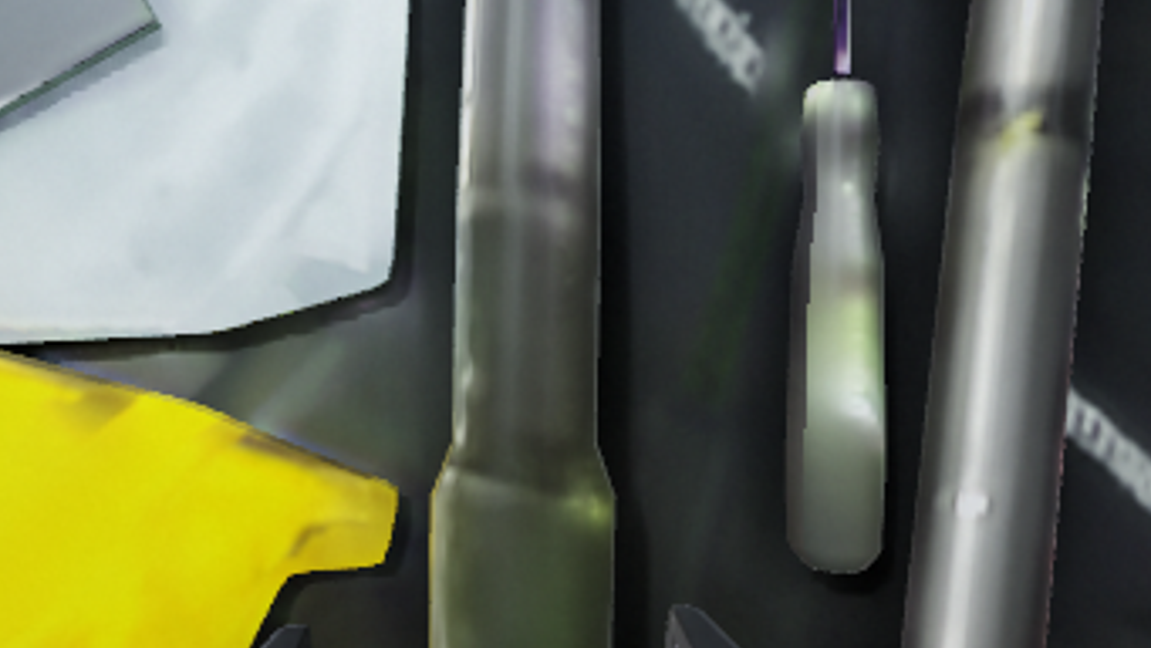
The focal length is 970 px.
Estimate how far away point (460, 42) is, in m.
0.15
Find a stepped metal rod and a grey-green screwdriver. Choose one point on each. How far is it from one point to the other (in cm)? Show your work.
Stepped metal rod: pixel (507, 599), depth ≈ 12.4 cm
Grey-green screwdriver: pixel (832, 271), depth ≈ 13.7 cm
Difference across the image ≈ 6.2 cm
Depth difference = 13.7 - 12.4 = 1.3 cm
Straight-line distance = √(difference across the image² + depth difference²) = √(6.2² + 1.3²) = 6.3 cm
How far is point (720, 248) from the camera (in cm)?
14.9
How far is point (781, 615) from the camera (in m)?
0.14
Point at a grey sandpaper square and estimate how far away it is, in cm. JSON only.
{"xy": [15, 5], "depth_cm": 14.3}
